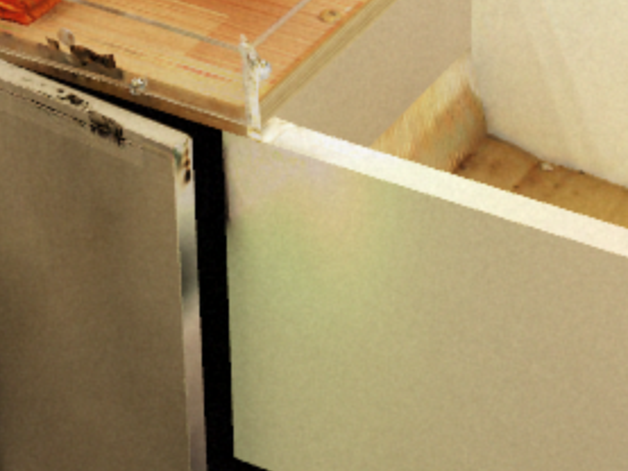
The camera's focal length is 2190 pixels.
The image puts point (332, 73) at a depth of 0.737 meters.
Looking through the camera, point (436, 14) is about 0.801 meters away.
The camera is separated from point (132, 5) by 0.743 meters.
In camera coordinates, point (298, 109) has a depth of 0.722 meters.
